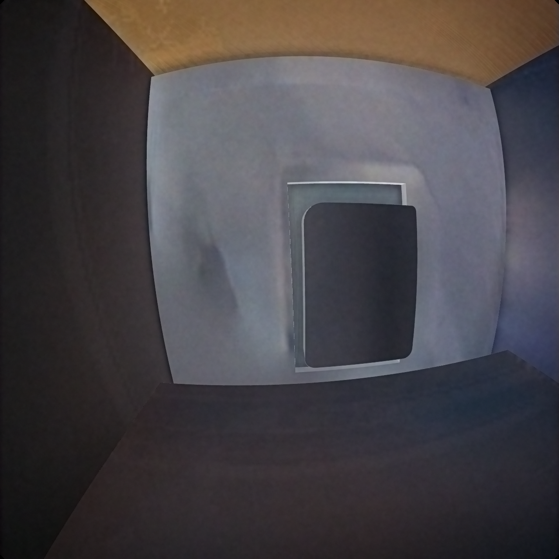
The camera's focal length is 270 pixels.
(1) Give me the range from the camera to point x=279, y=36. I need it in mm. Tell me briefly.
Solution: Depth: 144 millimeters.
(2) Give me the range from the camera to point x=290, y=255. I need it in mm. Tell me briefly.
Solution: Depth: 198 millimeters.
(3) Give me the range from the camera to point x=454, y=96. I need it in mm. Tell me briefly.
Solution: Depth: 167 millimeters.
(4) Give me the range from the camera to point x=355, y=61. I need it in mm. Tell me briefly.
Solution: Depth: 165 millimeters.
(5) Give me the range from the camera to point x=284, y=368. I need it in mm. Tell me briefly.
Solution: Depth: 215 millimeters.
